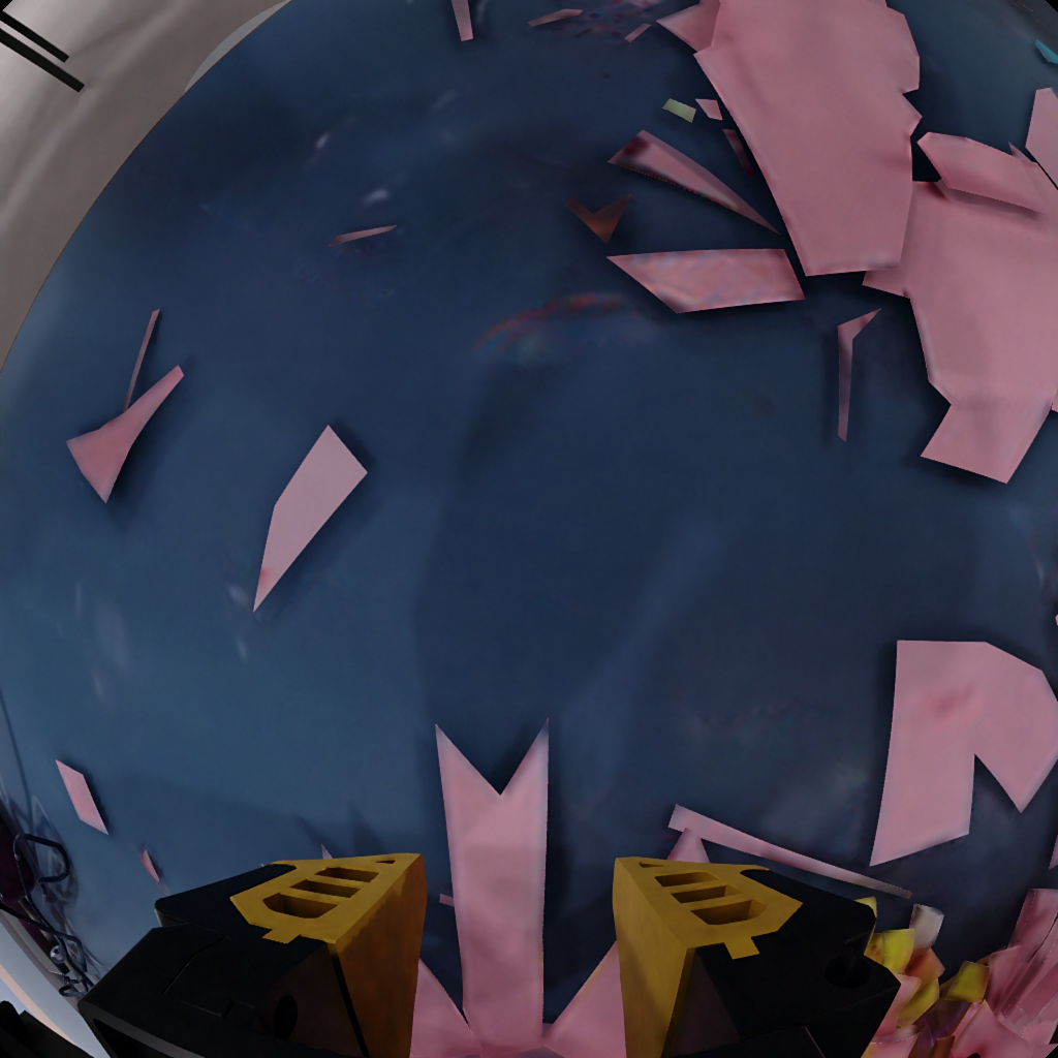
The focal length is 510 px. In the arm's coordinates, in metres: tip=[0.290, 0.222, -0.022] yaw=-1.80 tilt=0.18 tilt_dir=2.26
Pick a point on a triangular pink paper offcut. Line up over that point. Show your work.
Triangular pink paper offcut: at (103, 466)
Spot straight below the gripper: (521, 871)
Gap right in the image ≈ -0.126 m
Gap up in the image ≈ 0.101 m
Image right, in the arm's axes = (cos(yaw), sin(yaw)) = (cos(-1.80), sin(-1.80)) = (-0.227, -0.974)
Image up, in the arm's axes = (-sin(yaw), cos(yaw)) = (0.974, -0.227)
Move = gap right * image right + gap up * image up = -0.126 * (-0.227, -0.974) + 0.101 * (0.974, -0.227) = (0.127, 0.100) m
Goal = tip + move = (0.290, 0.222) + (0.127, 0.100) = (0.417, 0.322) m
Length of the move = sqrt(0.127^2 + 0.100^2) = 0.162 m
Lined up to begin with (within 0.02 m)? 0.162 >= 0.02, so no
